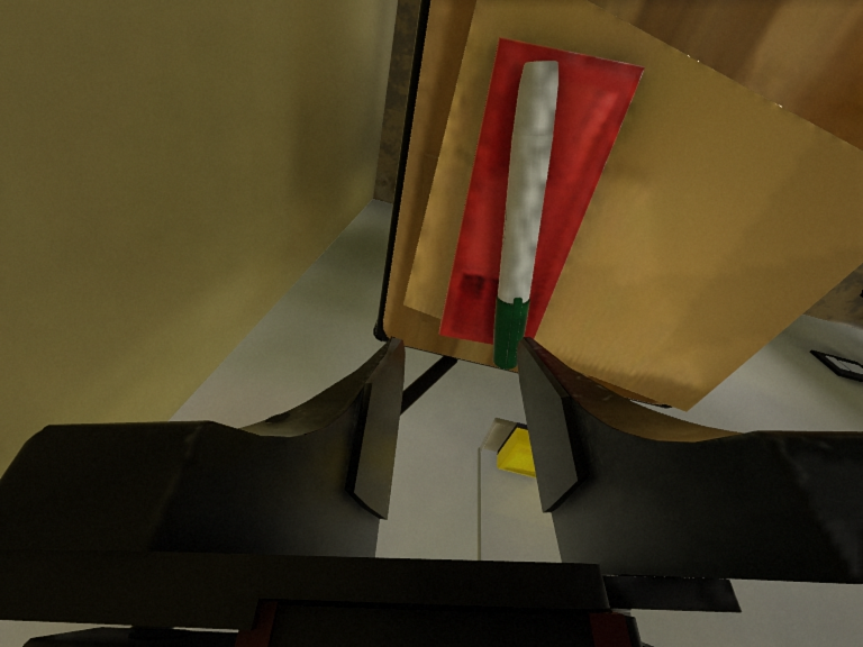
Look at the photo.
A grasp on the green marker seen at x=536, y=140 requires a jaw opening of about 0.016 m.
